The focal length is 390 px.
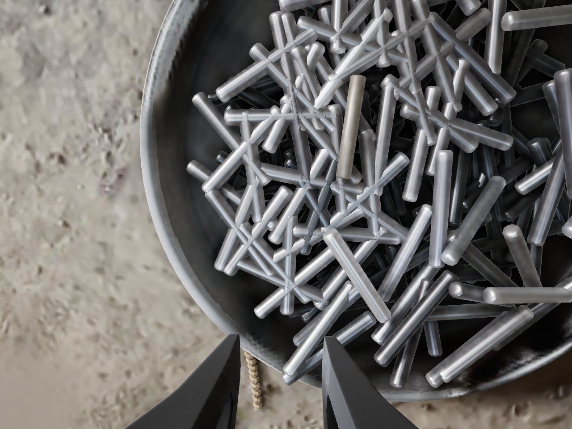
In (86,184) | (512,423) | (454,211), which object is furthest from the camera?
(512,423)

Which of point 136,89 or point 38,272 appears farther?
point 38,272

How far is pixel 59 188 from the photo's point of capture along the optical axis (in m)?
0.22

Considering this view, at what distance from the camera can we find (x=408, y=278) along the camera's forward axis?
8.43 inches

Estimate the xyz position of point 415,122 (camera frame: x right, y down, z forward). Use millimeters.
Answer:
(61, -43, 183)

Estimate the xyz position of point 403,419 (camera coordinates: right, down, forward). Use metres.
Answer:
(0.020, 0.035, 0.066)

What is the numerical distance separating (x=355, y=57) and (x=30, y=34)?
0.17 meters

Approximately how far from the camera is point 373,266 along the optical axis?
0.706ft

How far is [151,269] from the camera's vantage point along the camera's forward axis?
0.23 meters

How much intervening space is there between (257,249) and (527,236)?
14.0 cm

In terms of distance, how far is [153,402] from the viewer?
0.810ft

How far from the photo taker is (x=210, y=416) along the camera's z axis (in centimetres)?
7.3

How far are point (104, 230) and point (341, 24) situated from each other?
16.7 centimetres

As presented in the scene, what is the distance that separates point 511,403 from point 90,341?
26.0 cm

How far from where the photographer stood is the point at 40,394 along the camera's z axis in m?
0.25

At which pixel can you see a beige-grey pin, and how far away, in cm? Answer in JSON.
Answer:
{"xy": [351, 111], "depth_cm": 17.5}

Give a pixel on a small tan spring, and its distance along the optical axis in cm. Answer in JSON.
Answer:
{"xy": [252, 374], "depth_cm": 23.4}

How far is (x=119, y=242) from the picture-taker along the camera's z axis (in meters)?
0.23
